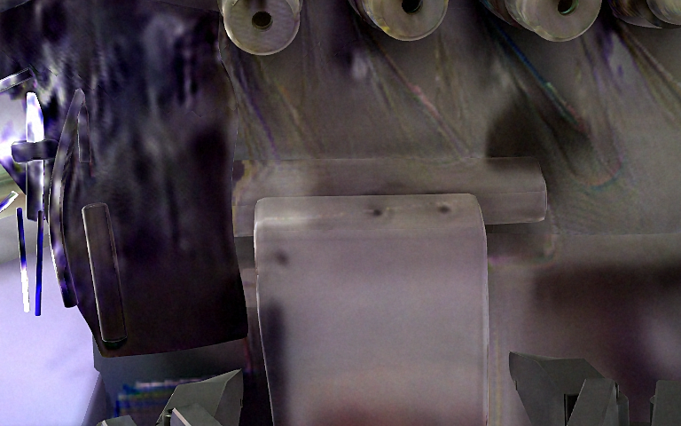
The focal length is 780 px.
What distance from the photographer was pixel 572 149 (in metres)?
0.239

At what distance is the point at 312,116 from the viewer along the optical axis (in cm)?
23.5

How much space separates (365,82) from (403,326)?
7.2 cm

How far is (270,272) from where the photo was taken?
224 mm

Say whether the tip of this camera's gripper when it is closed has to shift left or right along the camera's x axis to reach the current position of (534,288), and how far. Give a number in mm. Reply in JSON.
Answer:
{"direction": "right", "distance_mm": 53}

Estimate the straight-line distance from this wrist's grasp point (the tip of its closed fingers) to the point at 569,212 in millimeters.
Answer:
81

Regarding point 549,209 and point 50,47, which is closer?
point 50,47

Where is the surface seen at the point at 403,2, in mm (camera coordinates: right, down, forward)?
(15, -50, 184)

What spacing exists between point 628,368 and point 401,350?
8.7 centimetres

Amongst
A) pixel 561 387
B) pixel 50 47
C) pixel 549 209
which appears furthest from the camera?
pixel 549 209

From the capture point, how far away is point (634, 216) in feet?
0.829

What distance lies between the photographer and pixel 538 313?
0.257 meters

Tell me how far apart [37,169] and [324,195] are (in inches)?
3.43

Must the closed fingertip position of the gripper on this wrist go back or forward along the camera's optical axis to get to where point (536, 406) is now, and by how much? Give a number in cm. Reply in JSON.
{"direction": "back", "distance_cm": 3.6}

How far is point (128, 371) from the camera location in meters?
0.255

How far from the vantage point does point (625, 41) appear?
0.739 ft

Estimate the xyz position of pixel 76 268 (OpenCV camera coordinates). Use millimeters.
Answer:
(-80, 17, 237)

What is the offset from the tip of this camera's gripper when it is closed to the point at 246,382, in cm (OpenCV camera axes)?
(-4.0, 0.9, 1.9)

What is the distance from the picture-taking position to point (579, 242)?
0.256 m

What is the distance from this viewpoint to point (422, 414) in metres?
0.236

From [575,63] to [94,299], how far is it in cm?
15.9

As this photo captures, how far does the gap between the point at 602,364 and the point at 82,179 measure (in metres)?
0.179

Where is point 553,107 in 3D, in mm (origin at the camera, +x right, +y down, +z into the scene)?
(64, -31, 233)

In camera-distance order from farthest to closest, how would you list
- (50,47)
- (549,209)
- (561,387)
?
(549,209)
(50,47)
(561,387)

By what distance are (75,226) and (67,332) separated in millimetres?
52

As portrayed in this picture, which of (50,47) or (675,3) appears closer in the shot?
(675,3)

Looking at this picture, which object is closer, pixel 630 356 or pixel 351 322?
pixel 351 322
